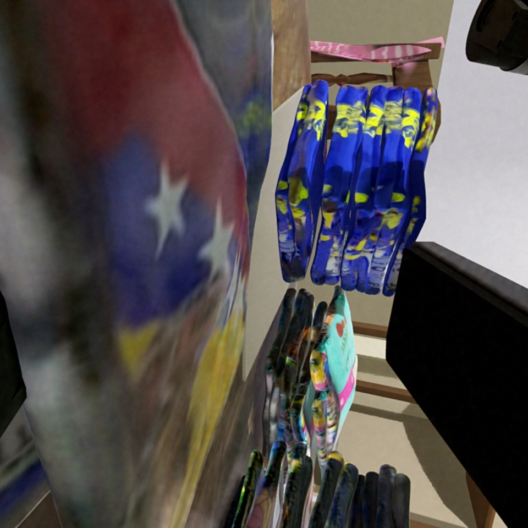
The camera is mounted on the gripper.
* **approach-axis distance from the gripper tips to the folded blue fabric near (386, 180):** 35.9 centimeters.
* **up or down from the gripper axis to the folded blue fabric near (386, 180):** Down.
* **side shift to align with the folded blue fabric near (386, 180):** 18.4 centimeters to the right.
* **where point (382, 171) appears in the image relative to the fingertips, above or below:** Above.
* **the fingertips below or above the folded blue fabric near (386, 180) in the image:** Below.
